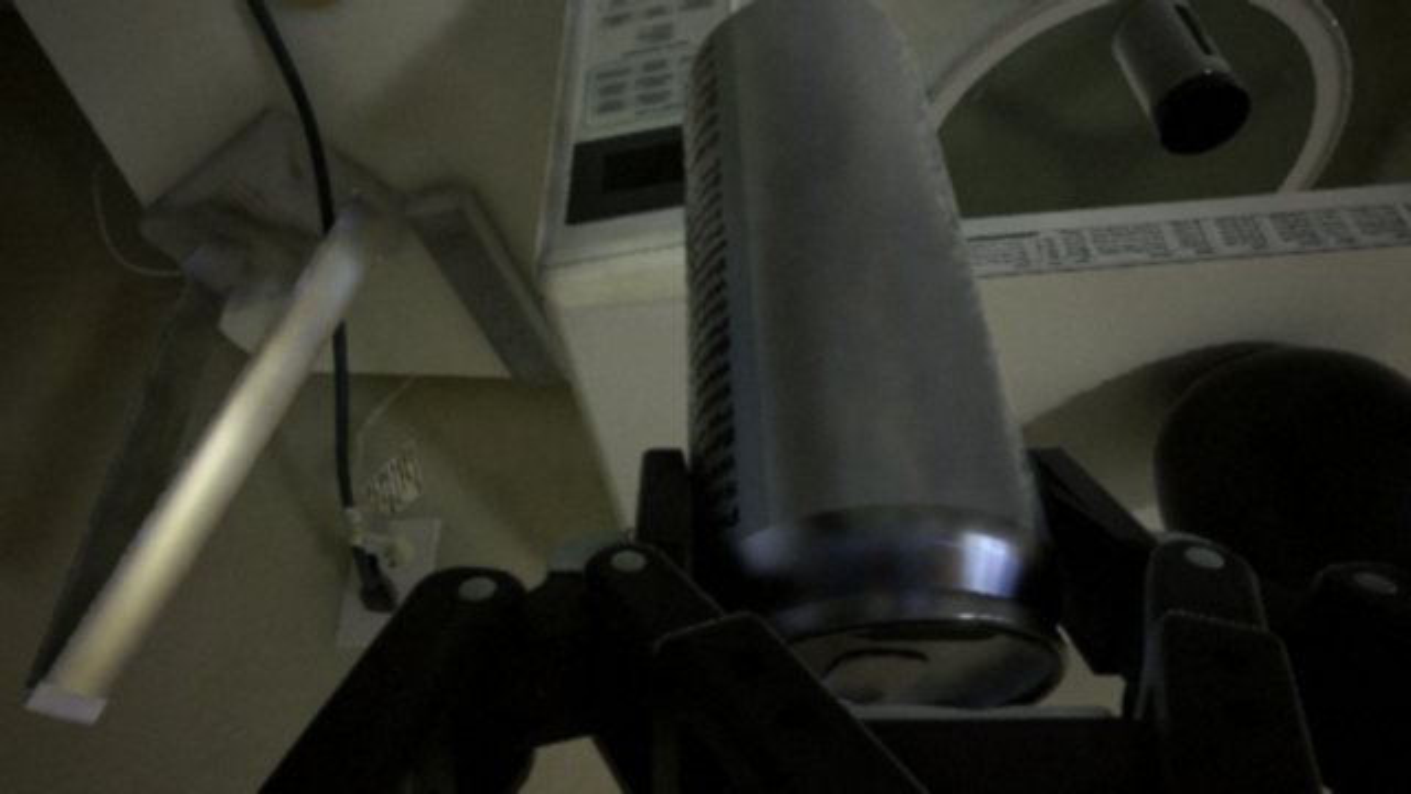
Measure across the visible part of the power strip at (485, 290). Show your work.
Real span ≈ 5.2 cm
Endpoints: (463, 306), (515, 270)
Span in the image = √((515 - 463)² + (306 - 270)²) = 63 px
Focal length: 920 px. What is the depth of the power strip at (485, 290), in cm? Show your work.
Depth = focal length × real span / span in the image = 920 × 5.2 / 63 = 75.9 cm
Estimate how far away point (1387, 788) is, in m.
0.113
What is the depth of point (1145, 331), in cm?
36.8
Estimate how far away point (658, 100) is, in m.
0.378
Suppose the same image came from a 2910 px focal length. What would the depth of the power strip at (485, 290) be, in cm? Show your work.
Depth = focal length × real span / span in the image = 2910 × 5.2 / 63 = 240.2 cm
